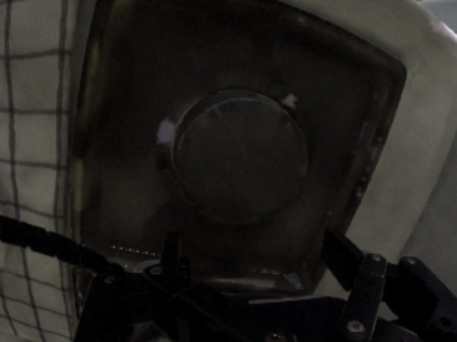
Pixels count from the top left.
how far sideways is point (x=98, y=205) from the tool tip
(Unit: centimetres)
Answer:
Left 11.3 cm.
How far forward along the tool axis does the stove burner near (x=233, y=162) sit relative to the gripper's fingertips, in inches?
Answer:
0.7 in.
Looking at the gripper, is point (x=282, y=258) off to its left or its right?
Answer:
Right.
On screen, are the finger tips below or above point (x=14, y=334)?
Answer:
Above.
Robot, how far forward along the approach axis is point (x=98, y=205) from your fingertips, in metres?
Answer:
0.055 m.
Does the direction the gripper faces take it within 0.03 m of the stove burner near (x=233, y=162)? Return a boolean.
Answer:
False
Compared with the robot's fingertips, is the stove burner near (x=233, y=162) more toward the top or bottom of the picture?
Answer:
Top.
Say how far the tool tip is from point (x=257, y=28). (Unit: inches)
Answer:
5.5 in.
